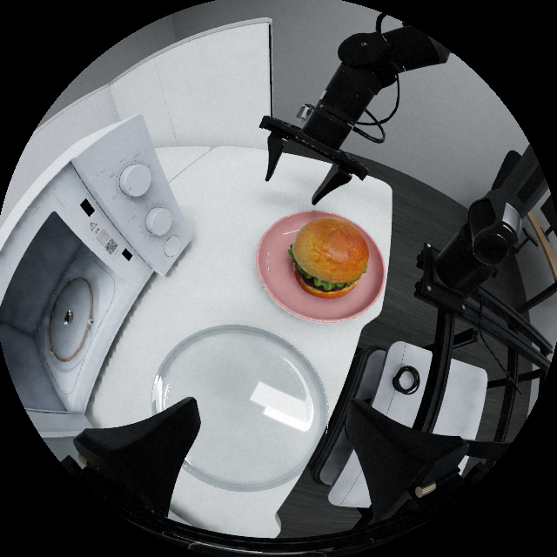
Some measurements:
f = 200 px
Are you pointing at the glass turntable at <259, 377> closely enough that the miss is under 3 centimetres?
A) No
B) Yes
A) No
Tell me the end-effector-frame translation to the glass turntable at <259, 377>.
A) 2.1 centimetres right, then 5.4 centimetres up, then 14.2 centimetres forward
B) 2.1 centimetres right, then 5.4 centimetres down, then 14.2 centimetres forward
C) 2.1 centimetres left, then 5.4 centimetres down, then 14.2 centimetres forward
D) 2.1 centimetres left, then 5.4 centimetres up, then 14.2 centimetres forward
C) 2.1 centimetres left, then 5.4 centimetres down, then 14.2 centimetres forward
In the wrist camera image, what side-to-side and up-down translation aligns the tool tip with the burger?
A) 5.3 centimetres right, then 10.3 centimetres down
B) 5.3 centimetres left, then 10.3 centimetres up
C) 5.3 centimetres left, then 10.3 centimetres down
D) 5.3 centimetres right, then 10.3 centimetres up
D) 5.3 centimetres right, then 10.3 centimetres up
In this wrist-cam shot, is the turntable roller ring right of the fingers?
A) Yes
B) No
B) No
